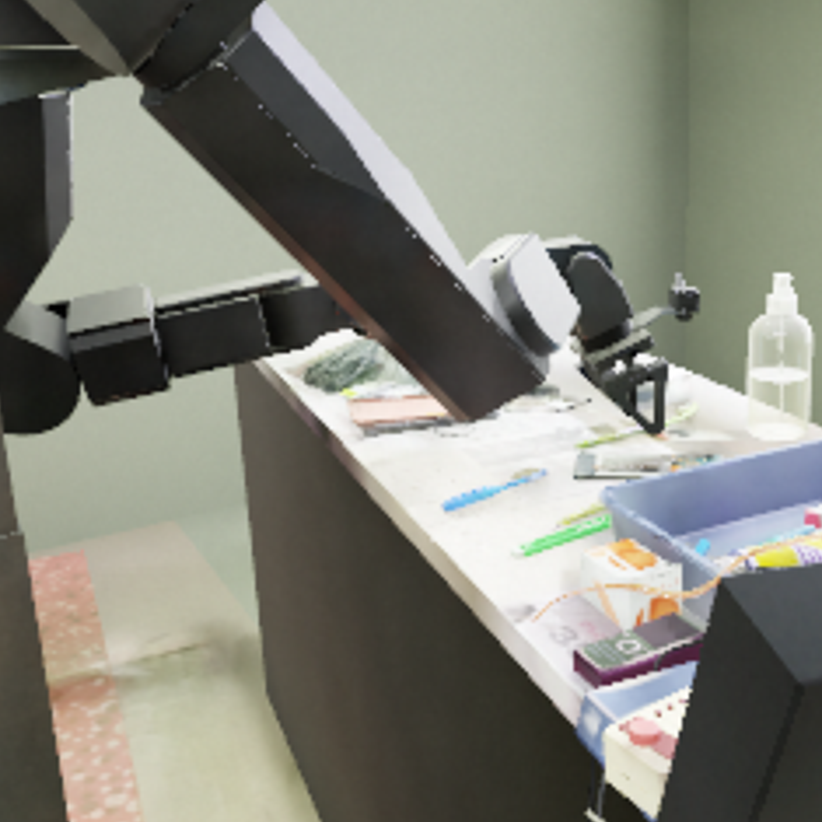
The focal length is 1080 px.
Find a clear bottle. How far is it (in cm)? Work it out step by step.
Position in the image: (774, 397)
Edge pixels: (777, 440), (782, 315)
Size in the image = √((782 - 777)² + (440 - 315)²) = 125 px
Real size ≈ 14.4 cm
Distance from the camera = focal length · real size / size in the image = 1080 · 14.4 / 125 = 124.4 cm
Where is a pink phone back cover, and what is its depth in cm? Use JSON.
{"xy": [407, 404], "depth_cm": 137.1}
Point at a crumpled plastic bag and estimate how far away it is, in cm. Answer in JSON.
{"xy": [358, 355], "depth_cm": 149.4}
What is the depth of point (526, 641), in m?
0.826
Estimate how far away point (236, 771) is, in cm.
198.7
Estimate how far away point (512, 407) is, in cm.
139.6
